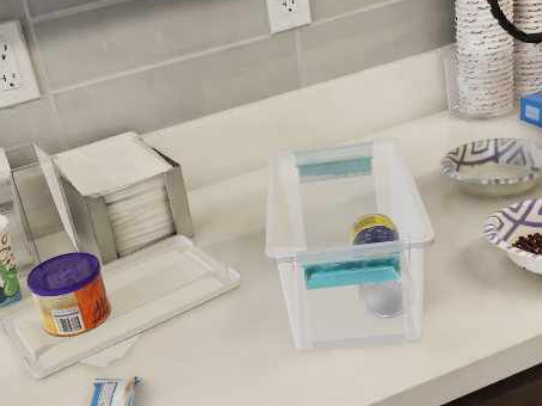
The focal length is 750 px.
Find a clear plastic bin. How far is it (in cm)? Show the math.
Position in the image: (315, 290)
Edges: (265, 253), (434, 234)
Size in the image = sqrt((434 - 265)^2 + (253 - 234)^2) = 170 px
Actual size: about 15.6 cm
Distance = focal length * actual size / size in the image = 750 * 15.6 / 170 = 68.8 cm
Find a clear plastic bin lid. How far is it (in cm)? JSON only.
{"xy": [156, 278], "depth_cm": 95.8}
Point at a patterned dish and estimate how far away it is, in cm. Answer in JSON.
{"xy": [524, 221], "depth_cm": 87.1}
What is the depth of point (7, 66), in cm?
104.7
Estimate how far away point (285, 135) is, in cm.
122.8
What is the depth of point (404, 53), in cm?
126.9
